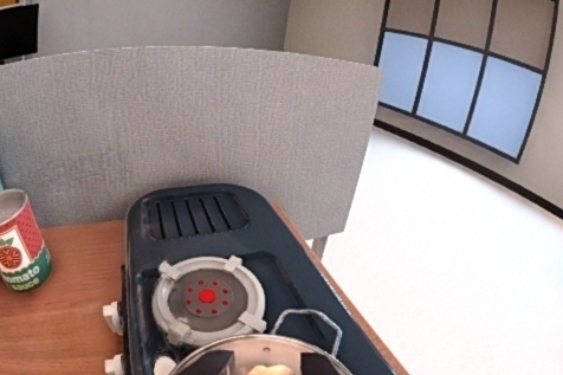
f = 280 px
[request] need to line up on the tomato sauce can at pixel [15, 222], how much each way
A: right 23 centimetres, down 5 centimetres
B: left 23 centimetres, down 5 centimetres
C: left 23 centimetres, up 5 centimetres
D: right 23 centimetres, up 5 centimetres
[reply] C
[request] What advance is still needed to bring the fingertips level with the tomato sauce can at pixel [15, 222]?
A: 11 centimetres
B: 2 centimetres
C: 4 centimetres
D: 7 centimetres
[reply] C
